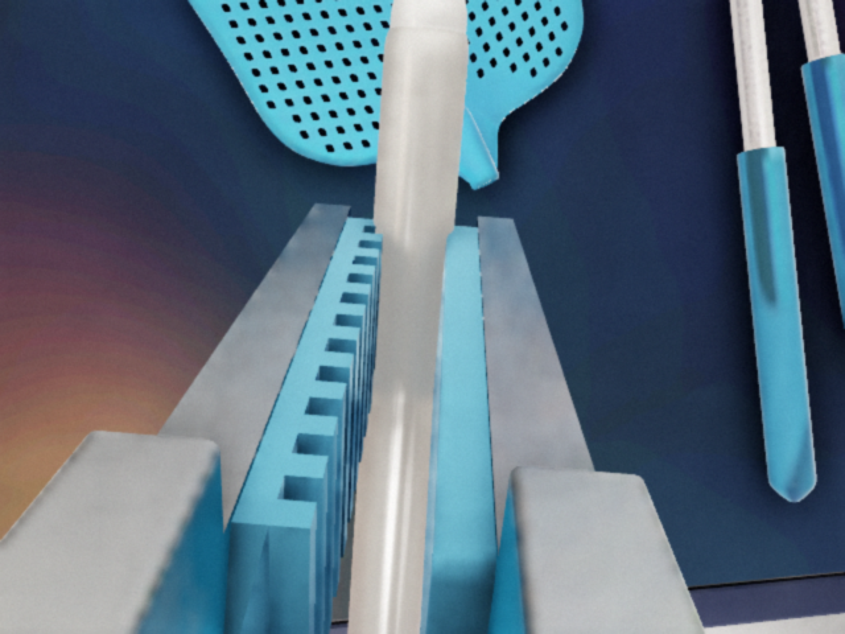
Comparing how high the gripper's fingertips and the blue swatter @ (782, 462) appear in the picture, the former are higher.
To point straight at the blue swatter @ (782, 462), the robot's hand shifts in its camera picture down.
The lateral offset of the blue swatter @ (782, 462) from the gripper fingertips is 93mm right.
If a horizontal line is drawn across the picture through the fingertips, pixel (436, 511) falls below it.
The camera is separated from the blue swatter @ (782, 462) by 220mm.
